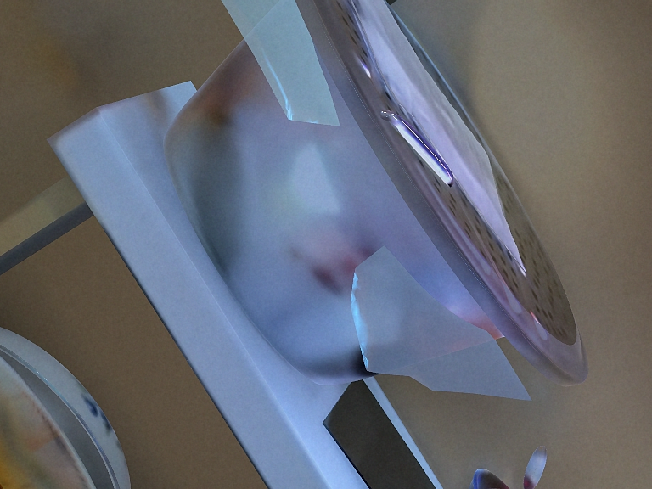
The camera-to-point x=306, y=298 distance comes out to 2.01 m.
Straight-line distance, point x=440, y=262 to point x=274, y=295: 0.11 m.
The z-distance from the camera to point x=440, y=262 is 1.99 m.
